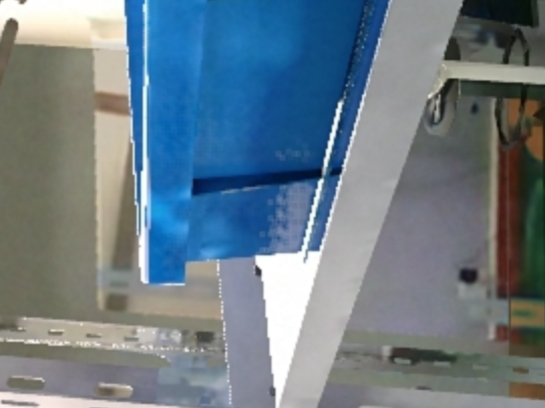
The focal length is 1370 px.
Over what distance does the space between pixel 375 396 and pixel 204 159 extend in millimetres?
352

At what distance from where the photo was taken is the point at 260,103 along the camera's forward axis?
464mm

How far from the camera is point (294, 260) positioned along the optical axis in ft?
2.24

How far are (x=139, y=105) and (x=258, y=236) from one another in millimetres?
93

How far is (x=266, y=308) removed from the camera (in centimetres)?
80.5

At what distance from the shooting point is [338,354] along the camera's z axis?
1842 millimetres

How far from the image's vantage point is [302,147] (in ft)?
1.62

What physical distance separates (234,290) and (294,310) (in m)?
0.12

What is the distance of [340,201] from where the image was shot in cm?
52.4

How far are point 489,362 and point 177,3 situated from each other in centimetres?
151.9

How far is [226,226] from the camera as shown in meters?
0.54

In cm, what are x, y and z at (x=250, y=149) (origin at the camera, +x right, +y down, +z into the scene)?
(-0.8, -1.9, 49.1)

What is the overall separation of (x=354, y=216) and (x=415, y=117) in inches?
2.83

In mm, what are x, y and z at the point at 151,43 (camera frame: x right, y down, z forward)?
(-36, -48, 411)

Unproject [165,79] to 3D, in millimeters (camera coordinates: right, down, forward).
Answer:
(-33, -39, 428)

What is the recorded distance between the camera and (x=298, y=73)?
45.1 cm

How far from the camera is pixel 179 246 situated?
533 millimetres

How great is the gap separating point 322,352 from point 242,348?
13.9cm
